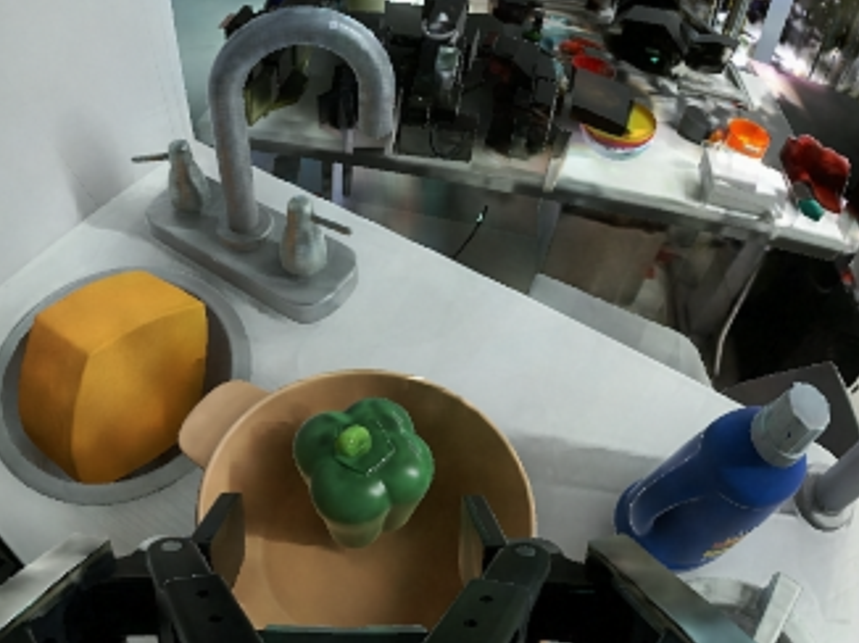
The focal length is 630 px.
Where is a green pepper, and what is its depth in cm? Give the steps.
Pixel: (378, 449)
Opposite edges: (311, 495), (422, 440)
Size in pixels = √((422 - 311)² + (495 - 440)²) = 124 px
Actual size ≈ 4.3 cm
Depth = focal length × actual size / size in pixels = 630 × 4.3 / 124 = 21.8 cm
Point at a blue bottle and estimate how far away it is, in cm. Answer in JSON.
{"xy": [673, 517], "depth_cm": 22.5}
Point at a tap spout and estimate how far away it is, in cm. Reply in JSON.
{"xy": [241, 204], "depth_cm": 36.7}
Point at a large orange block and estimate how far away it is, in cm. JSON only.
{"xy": [111, 346], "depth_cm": 29.4}
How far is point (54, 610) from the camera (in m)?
0.098
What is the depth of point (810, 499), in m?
0.271
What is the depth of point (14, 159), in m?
0.354
